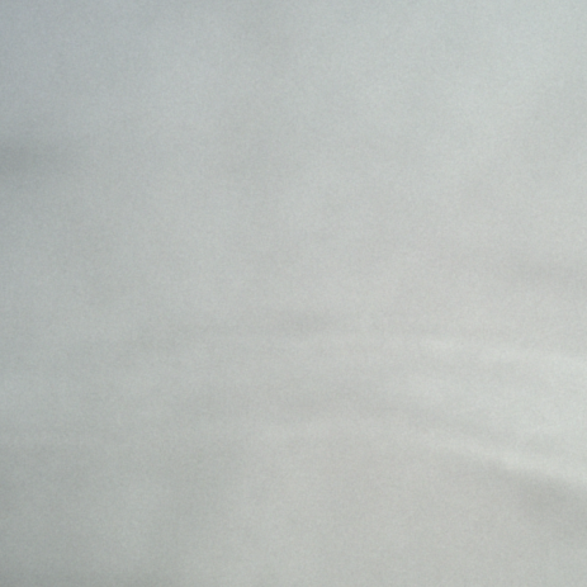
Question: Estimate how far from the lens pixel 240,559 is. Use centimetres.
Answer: 8.0

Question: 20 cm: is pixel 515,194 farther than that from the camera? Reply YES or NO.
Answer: NO

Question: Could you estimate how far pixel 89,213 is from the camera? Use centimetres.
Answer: 8.0

